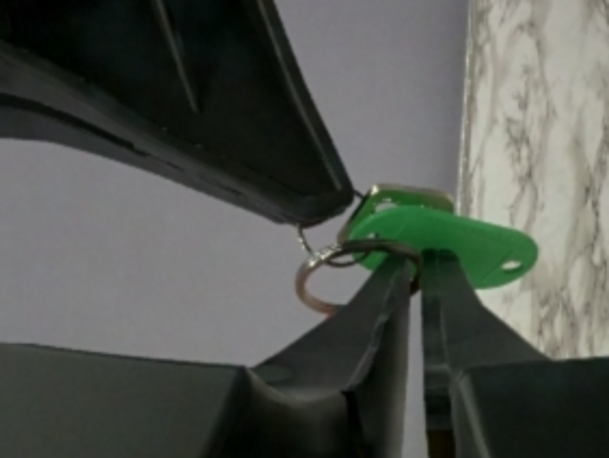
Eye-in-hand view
Question: For this image, determine the depth of the spot at 582,83. I need it in centimeters. No need to be exact. Answer in JSON.
Answer: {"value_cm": 49}

Question: What's the depth of the spot at 283,147 in this frame (centimeters)? No need to be exact. Answer in JSON.
Answer: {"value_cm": 14}

Question: If you measured from the camera, would the spot at 24,76 or the spot at 432,150 be closer? Answer in JSON.
Answer: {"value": "spot at 24,76"}

Question: Distance from camera: which is greater, the spot at 87,132 or the spot at 383,78? Answer in JSON.
Answer: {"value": "spot at 383,78"}

Question: Depth of the spot at 193,18 from the viewer (centimeters)? No need to be exact. Answer in JSON.
Answer: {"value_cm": 15}

Question: what is distance between the spot at 582,83 and the spot at 283,147
I need it in centimeters. No need to be exact. Answer in JSON.
Answer: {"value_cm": 44}

Question: Please estimate how far the spot at 432,150 lies from the spot at 383,78. I need it in centimeters. No need to be exact. Answer in JSON.
Answer: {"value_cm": 10}

